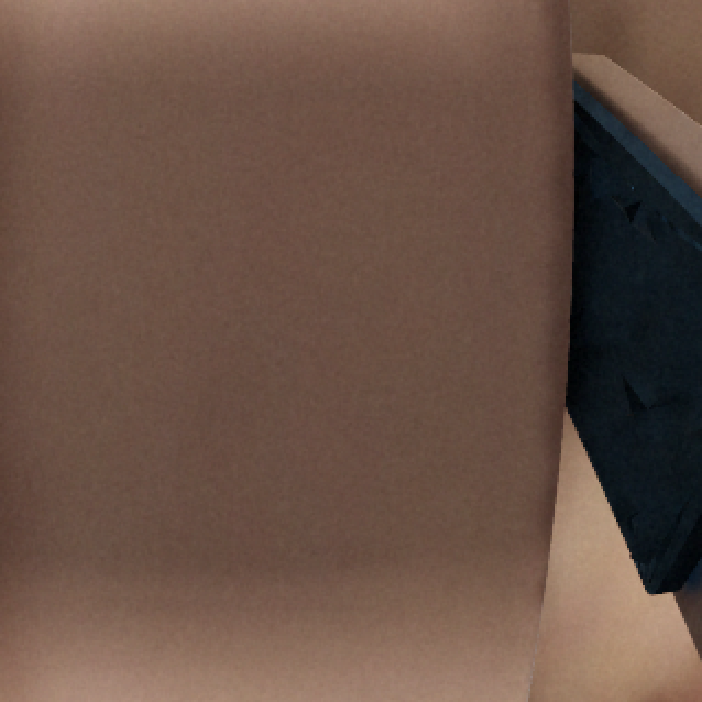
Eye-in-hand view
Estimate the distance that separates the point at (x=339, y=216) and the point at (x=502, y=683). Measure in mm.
43 millimeters.
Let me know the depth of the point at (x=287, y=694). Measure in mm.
65 millimeters.
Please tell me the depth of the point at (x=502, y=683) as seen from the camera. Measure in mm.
67 millimeters.
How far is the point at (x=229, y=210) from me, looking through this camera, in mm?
55 millimeters.
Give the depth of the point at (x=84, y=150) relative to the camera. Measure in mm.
53 millimeters.
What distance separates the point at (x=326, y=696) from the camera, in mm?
65 millimeters.
